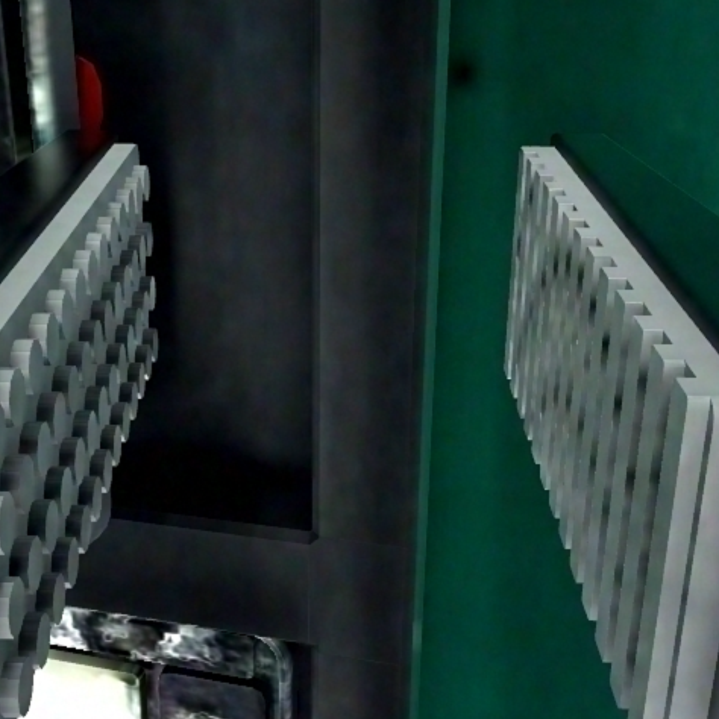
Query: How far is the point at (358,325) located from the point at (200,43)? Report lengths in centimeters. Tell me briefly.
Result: Taking depth into account, the point at (358,325) and the point at (200,43) are 3.9 centimeters apart.
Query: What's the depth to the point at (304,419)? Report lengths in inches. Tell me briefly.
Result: Measured from the camera, the point at (304,419) is 6.0 inches away.
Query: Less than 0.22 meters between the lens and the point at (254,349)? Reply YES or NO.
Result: YES
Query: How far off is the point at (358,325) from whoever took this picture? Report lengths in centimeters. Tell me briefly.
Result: The point at (358,325) appears at a camera distance of 13.0 centimeters.
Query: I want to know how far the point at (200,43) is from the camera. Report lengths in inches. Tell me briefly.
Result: The camera sees the point at (200,43) at a depth of 5.3 inches.
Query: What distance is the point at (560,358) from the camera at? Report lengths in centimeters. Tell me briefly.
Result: The z-distance from the camera to the point at (560,358) is 8.4 centimeters.
